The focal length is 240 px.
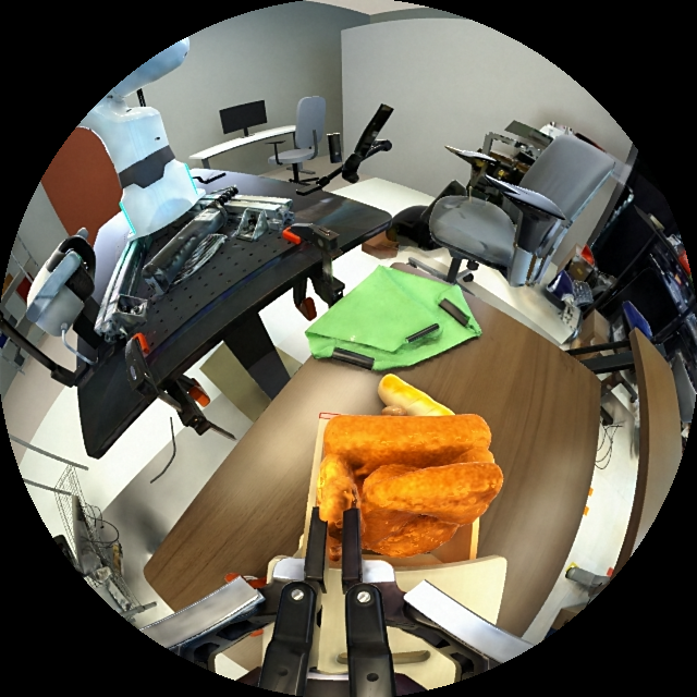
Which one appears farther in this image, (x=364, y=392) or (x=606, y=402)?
(x=606, y=402)

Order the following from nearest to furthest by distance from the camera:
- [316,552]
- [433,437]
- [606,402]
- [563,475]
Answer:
[316,552]
[433,437]
[563,475]
[606,402]

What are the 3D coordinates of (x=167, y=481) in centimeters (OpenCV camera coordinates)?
(-83.7, 61.6, 77.4)

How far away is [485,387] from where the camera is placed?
0.884 ft

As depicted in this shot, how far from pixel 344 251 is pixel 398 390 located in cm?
21.1

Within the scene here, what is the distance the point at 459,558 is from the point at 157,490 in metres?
1.272

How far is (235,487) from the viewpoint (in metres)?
0.210

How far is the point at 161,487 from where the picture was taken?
756 millimetres

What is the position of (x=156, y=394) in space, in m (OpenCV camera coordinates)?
(-0.188, 0.045, 0.181)

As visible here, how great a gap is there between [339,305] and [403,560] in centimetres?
30.2

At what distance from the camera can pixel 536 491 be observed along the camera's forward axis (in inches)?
7.54

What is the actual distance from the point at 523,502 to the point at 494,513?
0.138 ft

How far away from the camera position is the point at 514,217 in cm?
84.5

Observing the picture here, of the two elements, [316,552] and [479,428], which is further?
[479,428]

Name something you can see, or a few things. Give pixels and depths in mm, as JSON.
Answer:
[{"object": "green cloth", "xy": [394, 304], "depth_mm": 326}, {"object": "chunky orange toy", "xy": [444, 491], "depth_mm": 88}, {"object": "grey office chair", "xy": [475, 218], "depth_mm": 861}]

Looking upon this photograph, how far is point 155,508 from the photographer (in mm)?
693

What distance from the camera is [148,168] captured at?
0.715 ft

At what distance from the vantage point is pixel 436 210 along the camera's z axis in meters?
0.917
